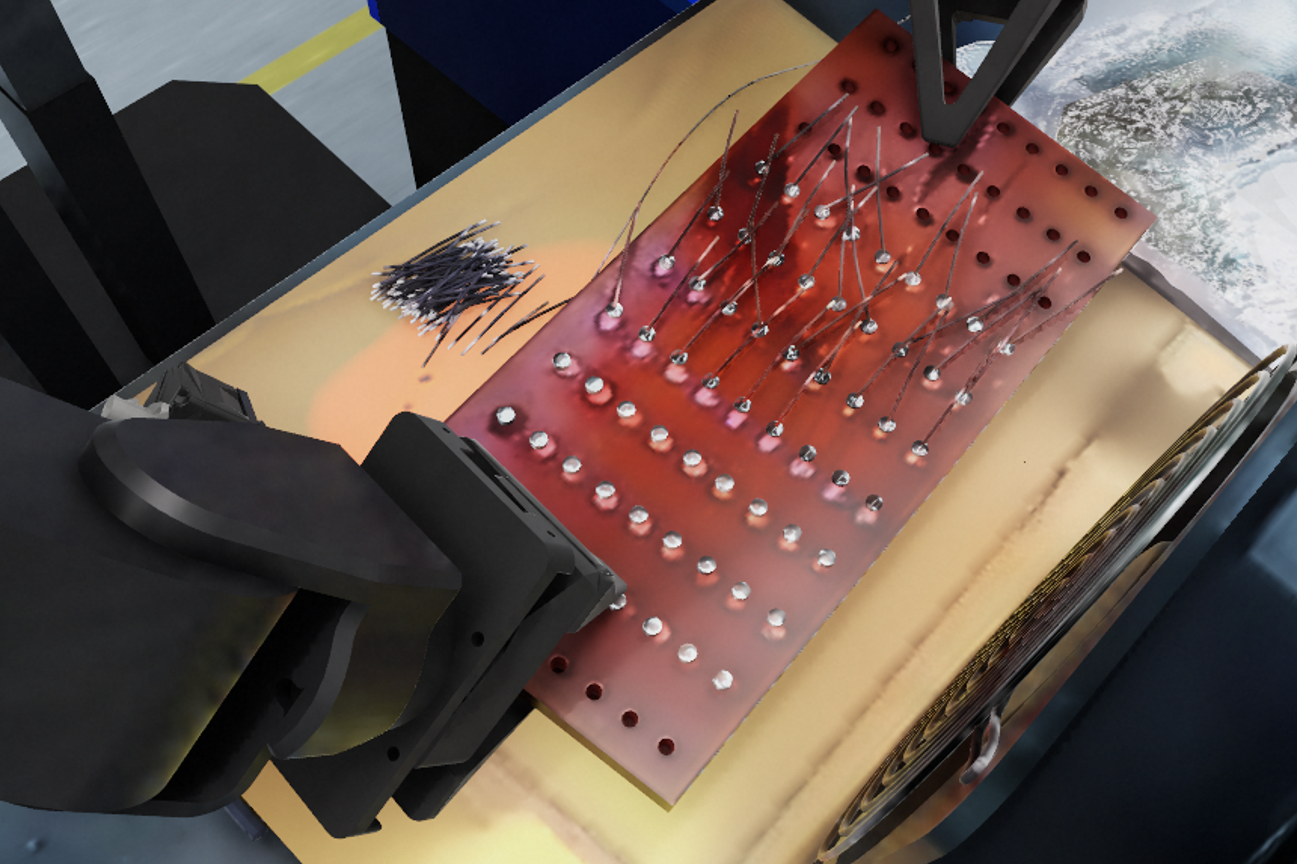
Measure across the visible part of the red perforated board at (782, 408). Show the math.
Physical span ≈ 14.9 cm
Edge pixels: (608, 263), (912, 517)
Span in pixels = √((912 - 608)² + (517 - 263)²) = 396 px
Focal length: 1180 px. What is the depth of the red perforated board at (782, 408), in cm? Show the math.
Distance from the camera = focal length × physical span / span in pixels = 1180 × 14.9 / 396 = 44.4 cm
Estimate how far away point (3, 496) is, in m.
0.20
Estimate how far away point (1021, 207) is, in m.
0.48
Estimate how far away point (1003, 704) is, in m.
0.27
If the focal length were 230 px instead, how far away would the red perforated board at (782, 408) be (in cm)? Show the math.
Distance from the camera = focal length × physical span / span in pixels = 230 × 14.9 / 396 = 8.7 cm
